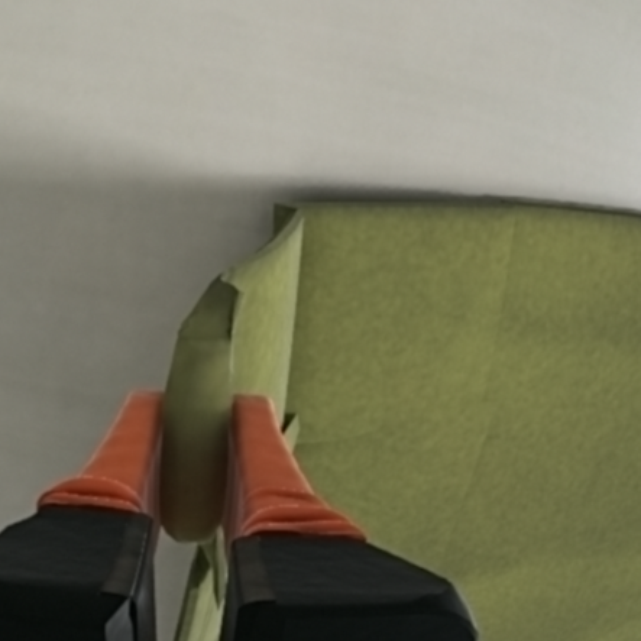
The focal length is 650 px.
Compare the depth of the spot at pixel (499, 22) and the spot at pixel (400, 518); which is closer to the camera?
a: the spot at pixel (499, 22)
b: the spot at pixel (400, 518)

a

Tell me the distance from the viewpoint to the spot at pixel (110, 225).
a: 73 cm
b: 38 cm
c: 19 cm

c

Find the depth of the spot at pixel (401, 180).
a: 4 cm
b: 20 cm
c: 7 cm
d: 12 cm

b

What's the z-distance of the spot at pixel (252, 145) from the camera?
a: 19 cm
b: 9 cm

a

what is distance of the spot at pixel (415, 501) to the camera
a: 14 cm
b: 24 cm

b

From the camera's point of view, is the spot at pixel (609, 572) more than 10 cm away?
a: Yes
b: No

a

